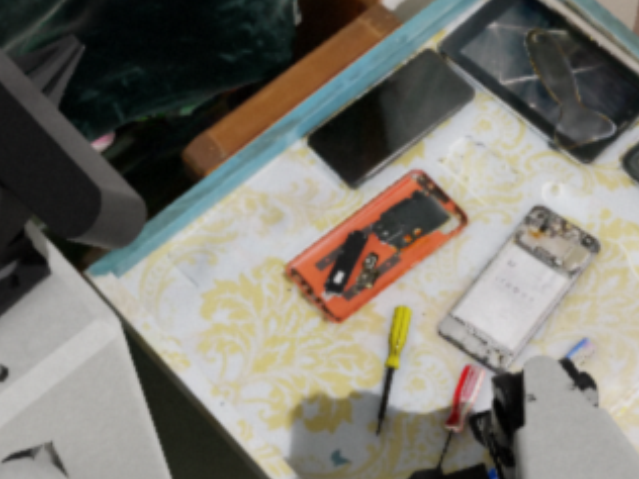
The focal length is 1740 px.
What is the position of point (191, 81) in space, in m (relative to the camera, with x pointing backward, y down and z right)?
(-1.745, -0.158, -0.129)

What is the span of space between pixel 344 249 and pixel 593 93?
29.3 cm

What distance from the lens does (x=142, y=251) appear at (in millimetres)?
1628

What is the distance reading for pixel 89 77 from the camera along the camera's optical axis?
5.591 ft

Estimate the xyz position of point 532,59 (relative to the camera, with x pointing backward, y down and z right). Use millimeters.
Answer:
(-1710, -177, 210)

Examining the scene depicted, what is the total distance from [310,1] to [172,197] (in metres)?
0.426

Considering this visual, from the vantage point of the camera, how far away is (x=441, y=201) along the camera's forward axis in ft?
5.432

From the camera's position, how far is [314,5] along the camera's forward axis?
188.3 cm

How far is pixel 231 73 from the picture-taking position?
1731 millimetres

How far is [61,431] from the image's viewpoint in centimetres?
91.7

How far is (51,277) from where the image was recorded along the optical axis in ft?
2.911

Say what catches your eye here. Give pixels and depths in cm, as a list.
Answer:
- orange phone back cover [308,261]: 163.2 cm
- red screwdriver [470,380]: 155.8 cm
- black phone screen [399,122]: 168.9 cm
- black tablet [502,43]: 172.3 cm
- yellow screwdriver [399,336]: 157.9 cm

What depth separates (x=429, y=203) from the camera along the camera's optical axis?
65.02 inches

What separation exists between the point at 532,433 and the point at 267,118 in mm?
572

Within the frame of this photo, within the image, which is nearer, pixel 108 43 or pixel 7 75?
pixel 7 75

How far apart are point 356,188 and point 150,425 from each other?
690 mm
